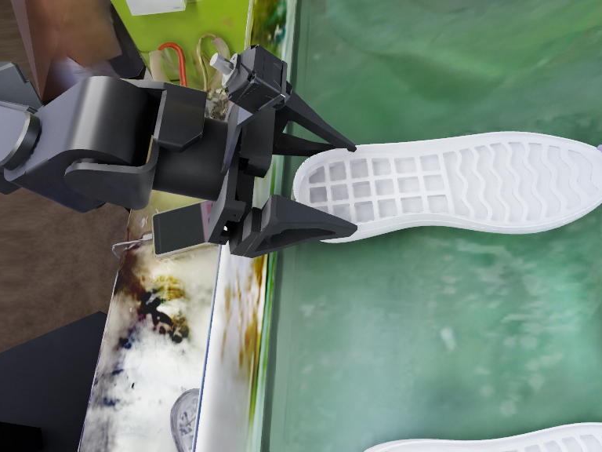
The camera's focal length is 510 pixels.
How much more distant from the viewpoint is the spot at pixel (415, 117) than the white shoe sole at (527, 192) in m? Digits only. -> 0.088
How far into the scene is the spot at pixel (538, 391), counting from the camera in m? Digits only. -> 0.358
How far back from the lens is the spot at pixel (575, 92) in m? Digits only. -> 0.459
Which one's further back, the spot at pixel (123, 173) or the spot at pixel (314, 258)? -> spot at pixel (314, 258)
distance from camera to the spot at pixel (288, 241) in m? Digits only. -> 0.369
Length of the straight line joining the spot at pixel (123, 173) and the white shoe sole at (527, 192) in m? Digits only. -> 0.280
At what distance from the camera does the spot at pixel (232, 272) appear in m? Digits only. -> 0.412
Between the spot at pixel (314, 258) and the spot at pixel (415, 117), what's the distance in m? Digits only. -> 0.162
